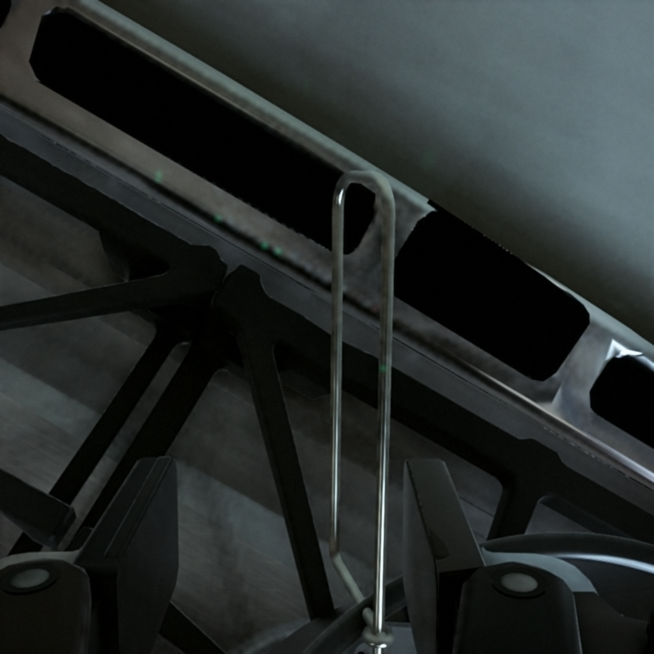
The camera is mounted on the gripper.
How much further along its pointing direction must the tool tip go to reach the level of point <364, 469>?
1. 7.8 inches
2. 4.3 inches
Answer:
1
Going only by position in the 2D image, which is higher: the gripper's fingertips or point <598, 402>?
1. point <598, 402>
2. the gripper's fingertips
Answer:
1
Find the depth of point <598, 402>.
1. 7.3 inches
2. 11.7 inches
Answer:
2
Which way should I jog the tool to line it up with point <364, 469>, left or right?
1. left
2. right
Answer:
2
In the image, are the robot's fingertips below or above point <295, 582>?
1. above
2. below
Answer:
1
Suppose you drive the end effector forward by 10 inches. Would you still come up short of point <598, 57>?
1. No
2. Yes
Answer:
1
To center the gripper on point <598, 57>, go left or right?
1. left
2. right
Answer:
2
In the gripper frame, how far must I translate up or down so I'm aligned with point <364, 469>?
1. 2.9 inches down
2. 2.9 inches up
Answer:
1
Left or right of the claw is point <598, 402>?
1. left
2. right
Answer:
2
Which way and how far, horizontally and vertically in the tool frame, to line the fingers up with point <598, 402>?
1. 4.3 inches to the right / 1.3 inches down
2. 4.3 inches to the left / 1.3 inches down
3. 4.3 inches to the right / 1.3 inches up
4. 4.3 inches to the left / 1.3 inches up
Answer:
1
